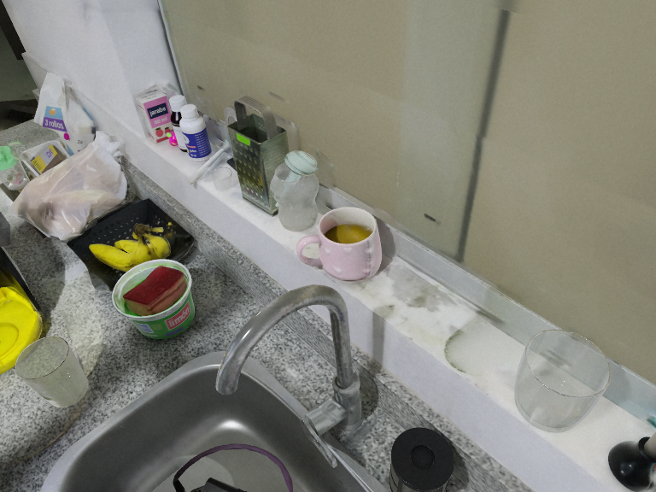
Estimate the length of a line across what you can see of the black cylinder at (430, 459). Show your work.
Actual size ~ 8.6 cm
Edge pixels: (391, 459), (454, 459)
Apparent size = 454 - 391 = 63 px
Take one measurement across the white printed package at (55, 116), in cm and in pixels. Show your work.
Actual size ~ 10.8 cm
Edge pixels: (43, 126), (77, 101)
Apparent size = sqrt((77 - 43)**2 + (126 - 101)**2) = 42 px
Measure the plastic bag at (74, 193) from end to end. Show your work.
Actual size ~ 25.3 cm
Edge pixels: (33, 225), (120, 159)
Apparent size = sqrt((120 - 33)**2 + (225 - 159)**2) = 109 px
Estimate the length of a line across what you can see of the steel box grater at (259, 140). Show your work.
Actual size ~ 20.7 cm
Edge pixels: (250, 97), (275, 216)
Apparent size = sqrt((275 - 250)**2 + (216 - 97)**2) = 122 px
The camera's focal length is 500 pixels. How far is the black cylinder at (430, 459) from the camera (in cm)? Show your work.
Depth = focal length * actual size / apparent size = 500 * 8.6 / 63 = 68.3 cm
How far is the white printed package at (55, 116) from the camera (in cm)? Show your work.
Depth = focal length * actual size / apparent size = 500 * 10.8 / 42 = 128.6 cm
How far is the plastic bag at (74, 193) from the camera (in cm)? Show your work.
Depth = focal length * actual size / apparent size = 500 * 25.3 / 109 = 116.1 cm
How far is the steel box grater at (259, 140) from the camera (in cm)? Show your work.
Depth = focal length * actual size / apparent size = 500 * 20.7 / 122 = 84.8 cm
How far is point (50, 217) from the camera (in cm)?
110.8
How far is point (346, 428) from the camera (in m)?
0.803
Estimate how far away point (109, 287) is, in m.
1.045
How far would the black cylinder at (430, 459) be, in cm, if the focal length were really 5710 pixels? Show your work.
Depth = focal length * actual size / apparent size = 5710 * 8.6 / 63 = 779.5 cm
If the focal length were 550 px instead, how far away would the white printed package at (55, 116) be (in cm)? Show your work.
Depth = focal length * actual size / apparent size = 550 * 10.8 / 42 = 141.4 cm
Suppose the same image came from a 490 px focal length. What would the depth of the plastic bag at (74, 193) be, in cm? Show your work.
Depth = focal length * actual size / apparent size = 490 * 25.3 / 109 = 113.7 cm
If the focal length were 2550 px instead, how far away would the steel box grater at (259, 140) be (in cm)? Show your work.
Depth = focal length * actual size / apparent size = 2550 * 20.7 / 122 = 432.7 cm
